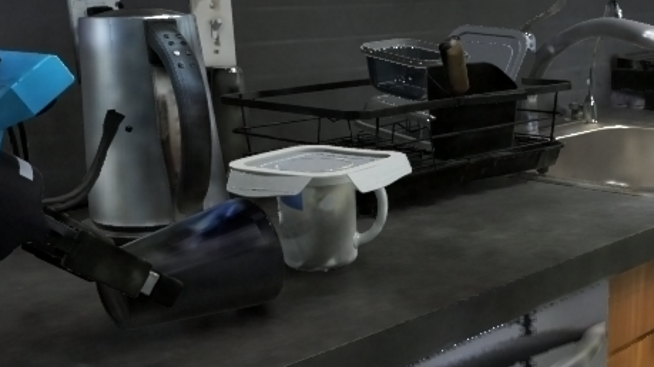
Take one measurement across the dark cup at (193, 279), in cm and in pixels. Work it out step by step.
True span ≈ 7.6 cm
Opposite edges: (174, 223), (205, 315)
Apparent span = √((205 - 174)² + (315 - 223)²) = 97 px
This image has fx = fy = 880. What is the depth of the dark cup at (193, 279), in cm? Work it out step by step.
Distance = focal length × true span / apparent span = 880 × 7.6 / 97 = 68.9 cm
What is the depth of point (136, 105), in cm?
89.8
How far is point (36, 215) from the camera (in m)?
0.577
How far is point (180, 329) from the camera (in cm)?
70.1
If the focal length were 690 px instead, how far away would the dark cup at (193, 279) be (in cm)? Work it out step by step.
Distance = focal length × true span / apparent span = 690 × 7.6 / 97 = 54.1 cm
